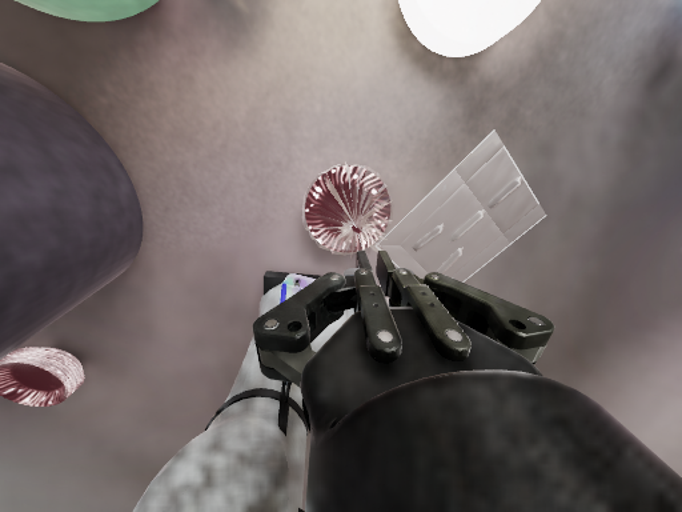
**Question:** distance camera the dark red streaked bowl at (15, 384)
(1) 47.6cm
(2) 25.4cm
(3) 89.3cm
(4) 13.5cm
**Answer:** 1

**Question:** How far does pixel (44, 4) lie from the point of view of this shot?
(1) 6.8cm
(2) 24.7cm
(3) 46.9cm
(4) 13.0cm
**Answer:** 2

**Question:** Compare the depth of pixel (91, 234) and pixel (558, 507); which is closer to the camera?
(1) pixel (558, 507)
(2) pixel (91, 234)
**Answer:** 1

**Question:** Distance from pixel (16, 234) to pixel (273, 351)?
(1) 34.2cm
(2) 58.0cm
(3) 98.6cm
(4) 167.5cm
**Answer:** 1

**Question:** the camera and pixel (426, 443) less than 5.2cm apart?
(1) No
(2) Yes
**Answer:** 2

**Question:** Work out how far pixel (16, 234) is from the camera's viewpoint.
(1) 21.2cm
(2) 12.3cm
**Answer:** 1

**Question:** How far off is pixel (273, 351) from whoever took this picture?
(1) 2.2cm
(2) 8.2cm
(3) 1.1cm
(4) 4.2cm
**Answer:** 2

